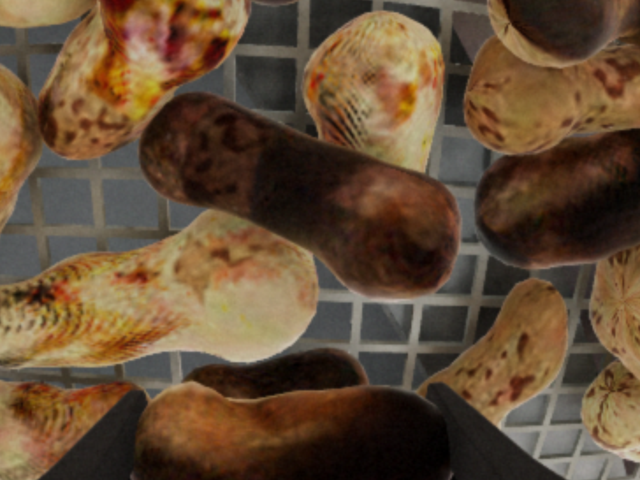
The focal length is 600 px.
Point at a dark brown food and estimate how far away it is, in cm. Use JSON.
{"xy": [292, 447], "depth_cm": 9.2}
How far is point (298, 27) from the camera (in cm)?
13.4
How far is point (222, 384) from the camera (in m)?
0.154
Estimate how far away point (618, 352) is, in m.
0.144
